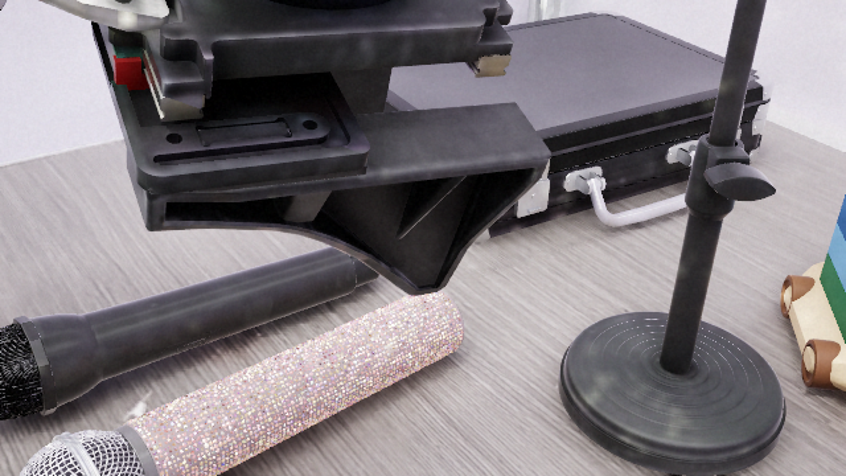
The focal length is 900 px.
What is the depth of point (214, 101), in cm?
20.3
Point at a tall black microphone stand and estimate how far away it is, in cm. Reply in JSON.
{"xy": [730, 399], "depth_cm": 44.9}
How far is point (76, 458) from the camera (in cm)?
36.1
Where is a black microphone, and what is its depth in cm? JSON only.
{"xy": [181, 321], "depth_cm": 47.4}
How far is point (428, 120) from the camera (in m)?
0.22
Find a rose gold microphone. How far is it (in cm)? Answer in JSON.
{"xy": [387, 332], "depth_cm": 46.0}
